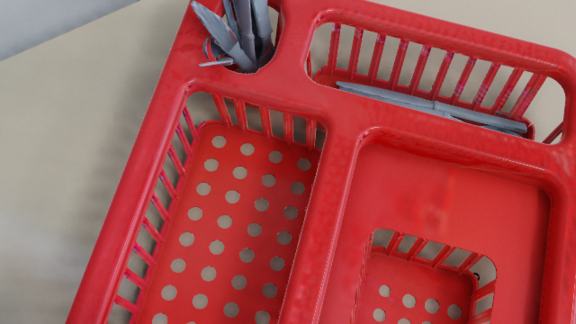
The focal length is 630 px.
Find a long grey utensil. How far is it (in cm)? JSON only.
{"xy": [465, 115], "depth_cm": 46.2}
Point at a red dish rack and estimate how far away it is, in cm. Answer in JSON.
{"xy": [404, 148], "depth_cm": 40.1}
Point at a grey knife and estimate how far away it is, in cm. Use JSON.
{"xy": [228, 40], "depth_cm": 40.7}
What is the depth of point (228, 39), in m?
0.407
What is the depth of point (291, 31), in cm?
41.0
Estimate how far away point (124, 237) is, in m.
0.352
